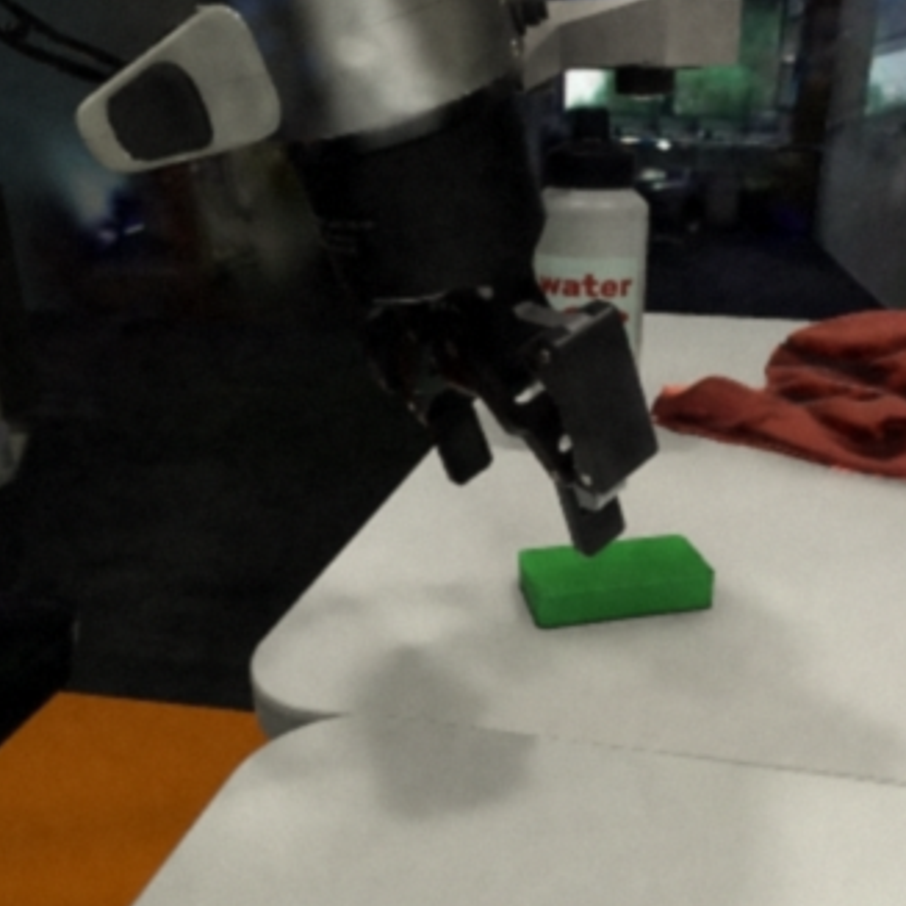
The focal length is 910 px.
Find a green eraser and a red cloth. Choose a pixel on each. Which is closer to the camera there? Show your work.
Green eraser: pixel (572, 588), depth ≈ 48.8 cm
Red cloth: pixel (865, 411), depth ≈ 77.7 cm
Compare the depths: 48.8 < 77.7
Closer to the camera: green eraser
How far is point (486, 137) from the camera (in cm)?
27.0
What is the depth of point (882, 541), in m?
0.594
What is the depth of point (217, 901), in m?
0.310
